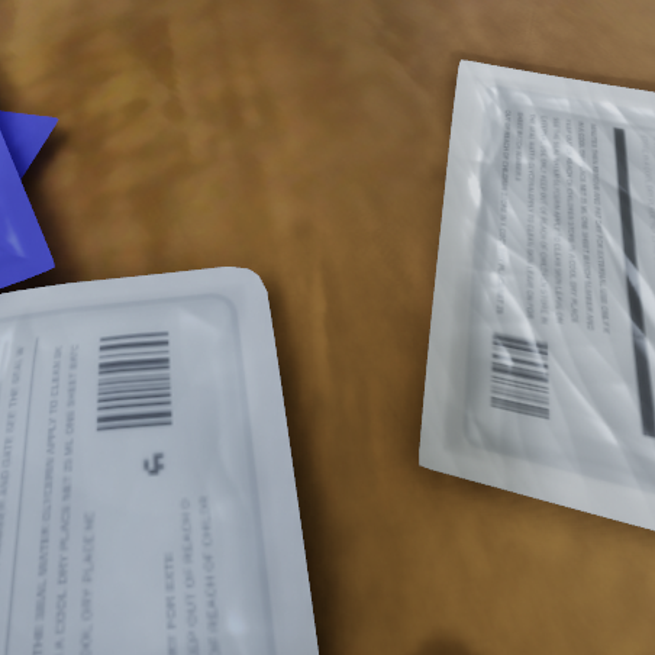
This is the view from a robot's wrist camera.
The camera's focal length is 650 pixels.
Prompt: Which of the point at <554, 323> and the point at <591, 119> is at the greater distance from the camera?
Options: the point at <591, 119> | the point at <554, 323>
Response: the point at <591, 119>

Prompt: How much distance separates the camera from the point at <171, 351>?
Options: 11.8 cm | 19.7 cm
Response: 11.8 cm

Prompt: What's the as-the-crow-flies distance from the point at <554, 323> to the point at <561, 464>?
Options: 3.1 cm | 6.5 cm | 0.7 cm | 1.5 cm
Response: 3.1 cm

Prompt: Range to the point at <260, 467>?
Options: 18.1 cm | 11.1 cm
Response: 11.1 cm

Prompt: Which lies at the greater depth: the point at <561, 464> or the point at <587, 244>?
Options: the point at <587, 244> | the point at <561, 464>
Response: the point at <587, 244>

Prompt: Where along the depth axis is the point at <223, 294>, counting from the camera?
Options: 22.7 cm | 12.6 cm
Response: 12.6 cm

